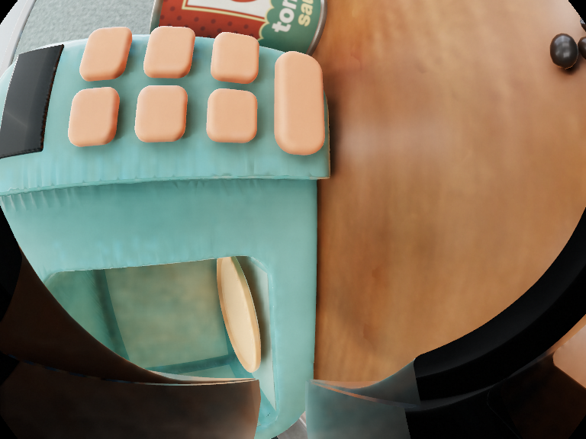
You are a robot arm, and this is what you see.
Seen from the camera, which is farther off, the surface at x=292, y=262 or the surface at x=194, y=120?
Answer:
the surface at x=292, y=262
Guess how far the surface at x=169, y=184 is from the lens. Use inches.
Answer:
3.2 inches
Which is closer to the camera if you compare the surface at x=136, y=270 and the surface at x=290, y=157?
Answer:
the surface at x=290, y=157
What distance is the surface at x=274, y=296 from the camera at? Use inches.
Answer:
4.2 inches
The surface at x=453, y=225 — depth? Use inches.
Answer:
2.3 inches
What is the distance between the surface at x=169, y=184 and the surface at x=136, y=270, measured point to point? Use inches.
Answer:
4.1 inches
Please determine how far apart the surface at x=290, y=157 and the surface at x=274, y=296 are. Use inches.
Answer:
2.4 inches
